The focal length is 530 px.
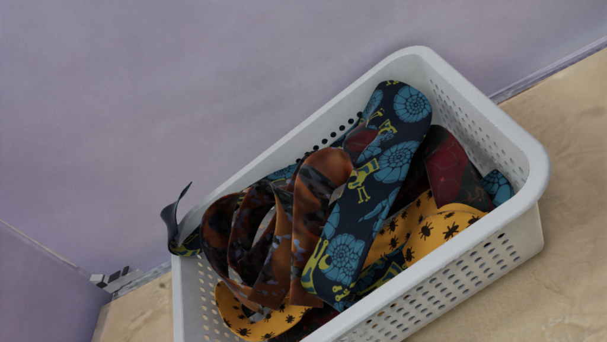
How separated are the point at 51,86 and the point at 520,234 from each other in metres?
0.513

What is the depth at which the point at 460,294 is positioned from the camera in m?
0.440

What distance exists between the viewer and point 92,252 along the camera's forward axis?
79.9 centimetres

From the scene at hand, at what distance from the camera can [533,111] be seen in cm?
53.5

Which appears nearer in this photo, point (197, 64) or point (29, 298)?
point (197, 64)

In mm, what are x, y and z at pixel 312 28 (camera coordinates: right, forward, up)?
(9, 559, 149)

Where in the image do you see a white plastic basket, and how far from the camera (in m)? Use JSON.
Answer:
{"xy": [442, 280], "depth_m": 0.411}

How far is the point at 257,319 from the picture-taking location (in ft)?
1.900

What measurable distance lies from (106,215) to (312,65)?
14.73 inches

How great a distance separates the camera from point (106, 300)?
2.747ft

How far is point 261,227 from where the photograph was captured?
2.266ft

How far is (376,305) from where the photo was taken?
37.5 centimetres

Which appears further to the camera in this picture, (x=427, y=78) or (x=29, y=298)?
(x=29, y=298)

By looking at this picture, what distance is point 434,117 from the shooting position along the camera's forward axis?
58.3 cm

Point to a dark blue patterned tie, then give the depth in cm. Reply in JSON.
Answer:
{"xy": [351, 231], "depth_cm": 42.9}

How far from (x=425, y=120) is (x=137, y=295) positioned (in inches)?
19.96

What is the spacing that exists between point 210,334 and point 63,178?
12.96 inches

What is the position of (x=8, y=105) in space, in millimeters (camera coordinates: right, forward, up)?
(-344, 618, 76)

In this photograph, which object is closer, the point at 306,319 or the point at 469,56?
the point at 306,319
